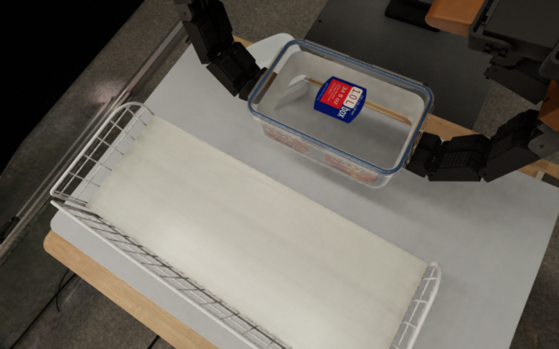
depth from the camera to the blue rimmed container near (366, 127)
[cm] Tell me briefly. Depth: 35.7 cm.
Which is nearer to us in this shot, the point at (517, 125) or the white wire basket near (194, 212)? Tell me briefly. The point at (517, 125) is nearer the lens.
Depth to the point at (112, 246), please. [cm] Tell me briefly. Depth: 33.9 cm.
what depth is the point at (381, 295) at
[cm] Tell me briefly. Roughly 34.0 cm from the viewpoint.
